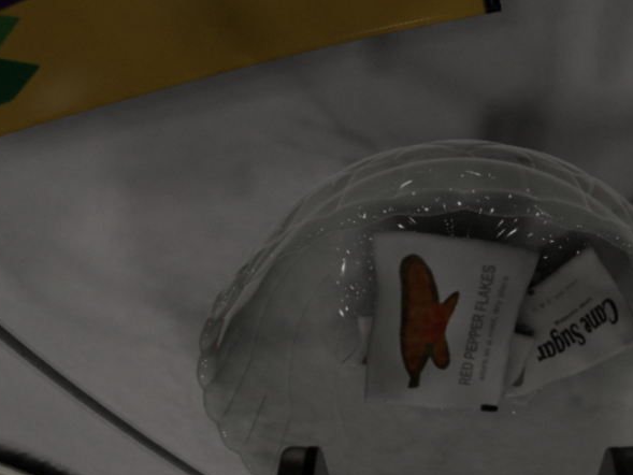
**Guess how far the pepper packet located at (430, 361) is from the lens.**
approximately 18.4 centimeters

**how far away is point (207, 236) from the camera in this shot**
approximately 19.8 centimeters

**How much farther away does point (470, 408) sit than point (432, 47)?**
approximately 3.9 centimeters

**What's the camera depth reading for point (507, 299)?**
approximately 17.1 centimeters

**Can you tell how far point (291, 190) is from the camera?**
approximately 18.2 centimeters

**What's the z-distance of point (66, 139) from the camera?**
approximately 18.7 centimeters

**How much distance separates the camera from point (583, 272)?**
approximately 16.9 centimeters

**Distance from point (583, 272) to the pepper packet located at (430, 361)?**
approximately 5.0 centimeters

